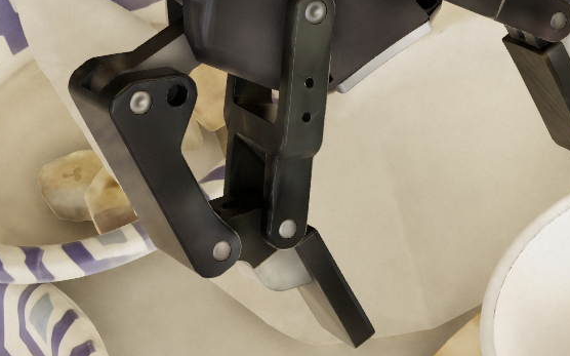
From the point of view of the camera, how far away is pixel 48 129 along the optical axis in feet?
3.052

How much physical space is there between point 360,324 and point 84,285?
0.158m

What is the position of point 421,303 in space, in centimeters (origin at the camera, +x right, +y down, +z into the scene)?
(4.0, 3.7, 84.7)

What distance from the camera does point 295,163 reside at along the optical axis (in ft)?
2.388

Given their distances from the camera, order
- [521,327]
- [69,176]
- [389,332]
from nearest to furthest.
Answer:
[521,327], [389,332], [69,176]

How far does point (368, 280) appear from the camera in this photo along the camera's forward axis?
85.8 cm

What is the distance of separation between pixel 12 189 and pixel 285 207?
207mm

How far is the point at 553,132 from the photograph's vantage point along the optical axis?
789 millimetres

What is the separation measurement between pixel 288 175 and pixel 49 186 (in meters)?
0.186

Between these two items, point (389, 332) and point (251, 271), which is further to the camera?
point (389, 332)

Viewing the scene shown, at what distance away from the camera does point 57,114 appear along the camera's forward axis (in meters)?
0.934

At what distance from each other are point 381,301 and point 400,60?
0.306 ft

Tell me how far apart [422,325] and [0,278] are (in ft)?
0.414

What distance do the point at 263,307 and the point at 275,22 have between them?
0.152 metres

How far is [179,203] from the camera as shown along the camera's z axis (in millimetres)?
715

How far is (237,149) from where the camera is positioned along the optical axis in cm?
74.5

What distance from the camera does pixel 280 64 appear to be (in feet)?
2.365

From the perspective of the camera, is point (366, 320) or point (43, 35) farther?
point (43, 35)

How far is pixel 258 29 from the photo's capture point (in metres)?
0.716

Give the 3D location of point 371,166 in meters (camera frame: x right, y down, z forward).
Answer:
(0.027, -0.003, 0.887)

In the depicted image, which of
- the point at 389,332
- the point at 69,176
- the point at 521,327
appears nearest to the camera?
the point at 521,327

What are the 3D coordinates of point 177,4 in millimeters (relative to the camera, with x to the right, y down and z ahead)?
(-27, -44, 721)

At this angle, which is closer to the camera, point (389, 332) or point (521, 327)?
point (521, 327)
